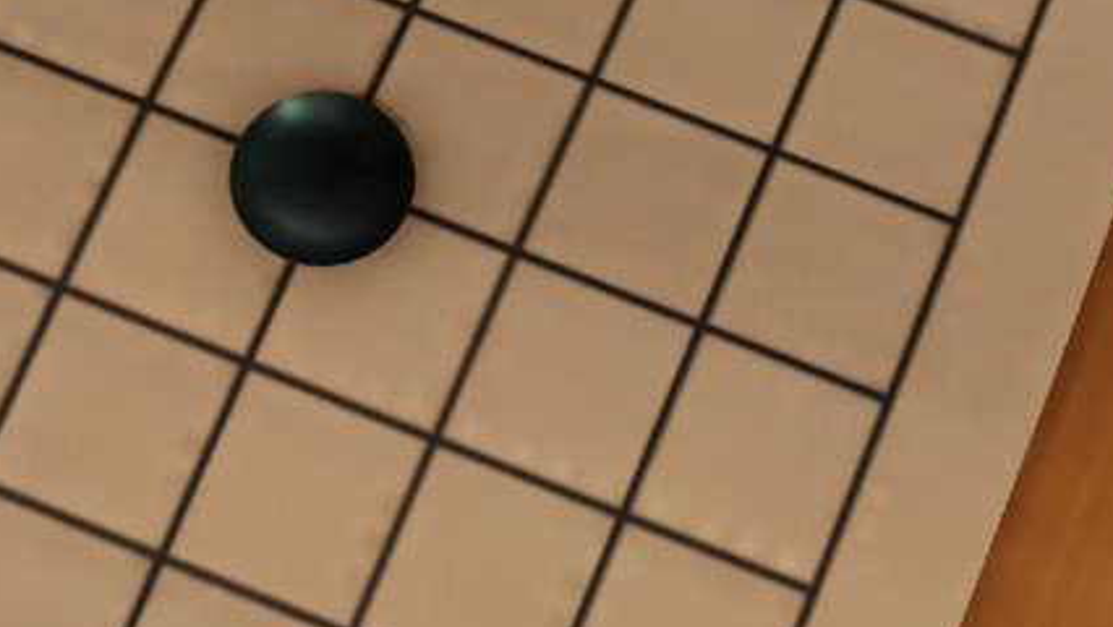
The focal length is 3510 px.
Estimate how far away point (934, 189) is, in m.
0.41
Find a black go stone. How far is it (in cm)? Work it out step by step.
Pixel: (317, 199)
Edge pixels: (258, 114), (386, 242)
Size in pixels = √((386 − 258)² + (242 − 114)²) = 181 px
Actual size ≈ 2.1 cm
Distance = focal length × actual size ÷ size in pixels = 3510 × 2.1 ÷ 181 = 40.7 cm
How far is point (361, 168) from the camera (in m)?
0.39
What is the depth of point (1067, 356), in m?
0.40
